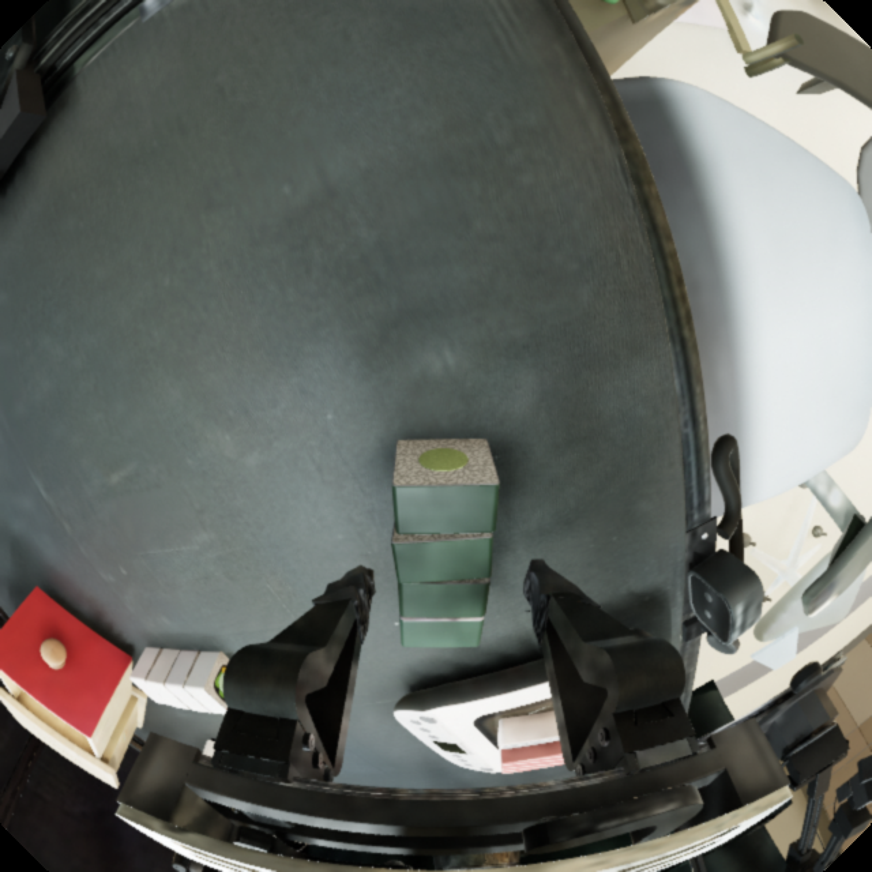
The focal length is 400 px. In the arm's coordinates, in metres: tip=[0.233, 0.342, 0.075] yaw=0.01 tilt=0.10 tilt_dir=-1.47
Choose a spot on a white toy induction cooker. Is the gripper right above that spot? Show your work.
White toy induction cooker: at (454, 732)
Where the gripper would land: (445, 522)
Gap right in the picture ≈ 0.007 m
Gap up in the picture ≈ -0.160 m
Picture right, in the arm's axes = (cos(yaw), sin(yaw)) = (cos(0.01), sin(0.01)) = (1.000, 0.010)
Picture up, in the arm's axes = (-sin(yaw), cos(yaw)) = (-0.010, 1.000)
Move = gap right * picture right + gap up * picture up = 0.007 * (1.000, 0.010) + (-0.160) * (-0.010, 1.000) = (0.009, -0.160) m
Target = tip + move = (0.233, 0.342) + (0.009, -0.160) = (0.242, 0.182) m
Length of the move = sqrt(0.009^2 + (-0.160)^2) = 0.160 m
Lined up (within 0.02 m)? 0.160 >= 0.02, so no
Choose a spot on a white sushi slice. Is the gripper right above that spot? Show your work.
White sushi slice: at (160, 681)
Where the gripper would land: (445, 522)
Gap right in the picture ≈ -0.207 m
Gap up in the picture ≈ -0.138 m
Picture right, in the arm's axes = (cos(yaw), sin(yaw)) = (cos(0.01), sin(0.01)) = (1.000, 0.010)
Picture up, in the arm's axes = (-sin(yaw), cos(yaw)) = (-0.010, 1.000)
Move = gap right * picture right + gap up * picture up = -0.207 * (1.000, 0.010) + (-0.138) * (-0.010, 1.000) = (-0.206, -0.140) m
Target = tip + move = (0.233, 0.342) + (-0.206, -0.140) = (0.027, 0.202) m
Length of the move = sqrt((-0.206)^2 + (-0.140)^2) = 0.249 m
Lined up (within 0.02 m)? 0.249 >= 0.02, so no
